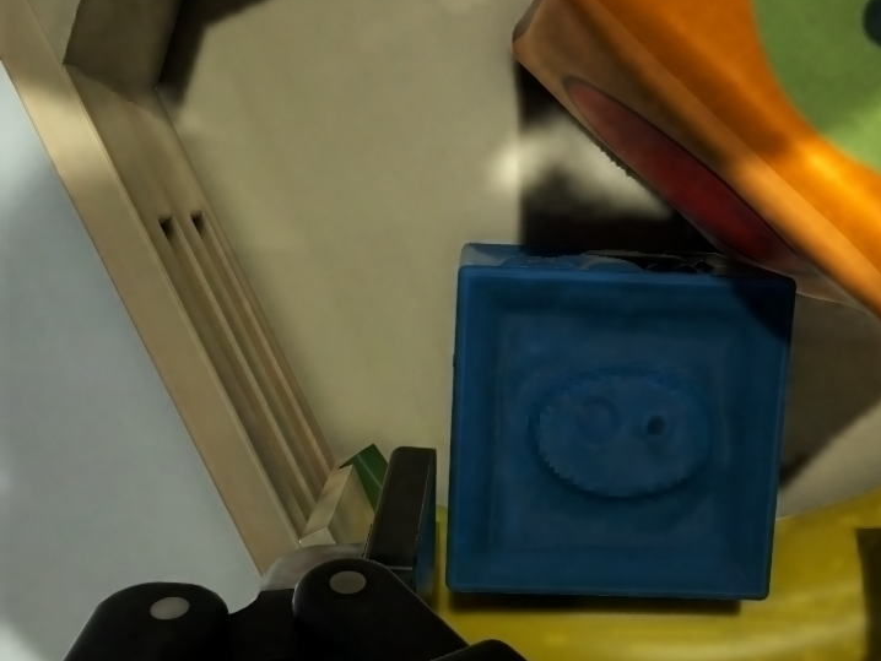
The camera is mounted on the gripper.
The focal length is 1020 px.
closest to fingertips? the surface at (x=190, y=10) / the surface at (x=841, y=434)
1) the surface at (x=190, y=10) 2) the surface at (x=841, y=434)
2
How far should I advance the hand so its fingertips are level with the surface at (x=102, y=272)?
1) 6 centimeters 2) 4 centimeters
1
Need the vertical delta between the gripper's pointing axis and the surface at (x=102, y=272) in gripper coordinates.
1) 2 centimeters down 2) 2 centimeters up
2
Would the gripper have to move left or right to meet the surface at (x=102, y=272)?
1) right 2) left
2
